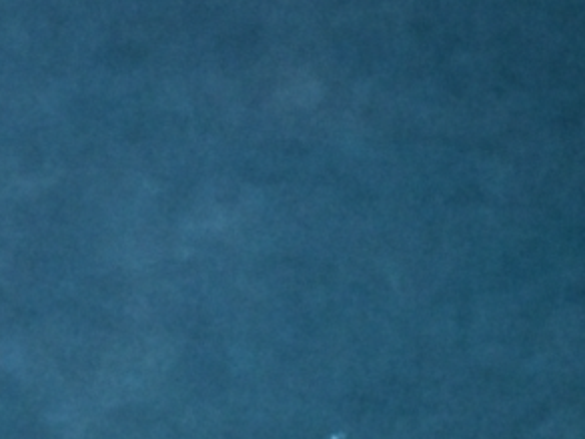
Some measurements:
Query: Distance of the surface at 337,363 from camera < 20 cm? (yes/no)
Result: No
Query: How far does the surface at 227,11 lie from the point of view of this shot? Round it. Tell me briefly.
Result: Depth: 36 cm.
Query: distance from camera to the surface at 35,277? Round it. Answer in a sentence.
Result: I'd say 38 cm.
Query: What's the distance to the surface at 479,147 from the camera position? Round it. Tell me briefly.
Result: Estimated at 38 cm.
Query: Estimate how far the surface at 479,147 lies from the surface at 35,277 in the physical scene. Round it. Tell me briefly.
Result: Close to 11 cm.
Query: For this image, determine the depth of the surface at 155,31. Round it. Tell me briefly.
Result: Depth: 37 cm.
